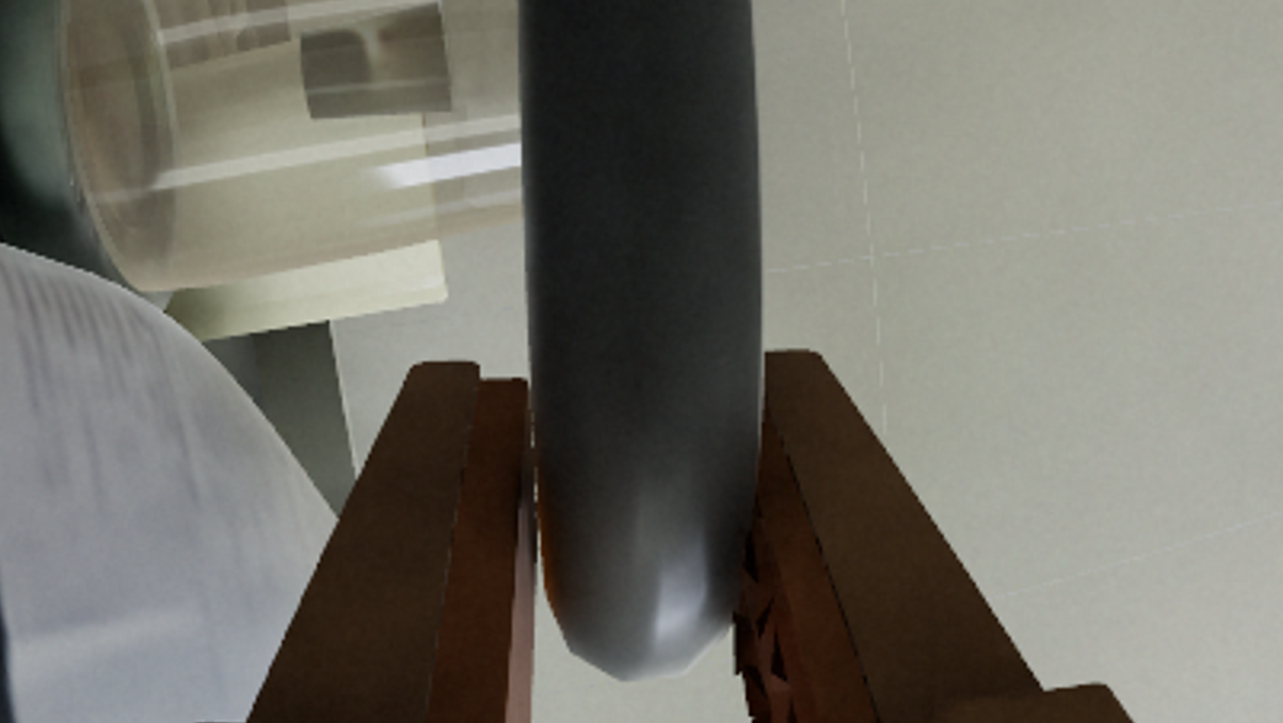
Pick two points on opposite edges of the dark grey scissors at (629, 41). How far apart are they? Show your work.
True span ≈ 1.1 cm
Edge pixels: (518, 45), (755, 37)
Span in pixels = √((755 - 518)² + (45 - 37)²) = 237 px
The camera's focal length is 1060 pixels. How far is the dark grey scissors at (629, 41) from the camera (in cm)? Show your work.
Depth = focal length × true span / span in pixels = 1060 × 1.1 / 237 = 4.9 cm
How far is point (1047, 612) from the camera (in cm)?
84.2
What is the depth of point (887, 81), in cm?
75.8
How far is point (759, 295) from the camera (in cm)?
4.8
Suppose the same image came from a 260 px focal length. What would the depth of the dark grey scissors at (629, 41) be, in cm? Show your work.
Depth = focal length × true span / span in pixels = 260 × 1.1 / 237 = 1.2 cm
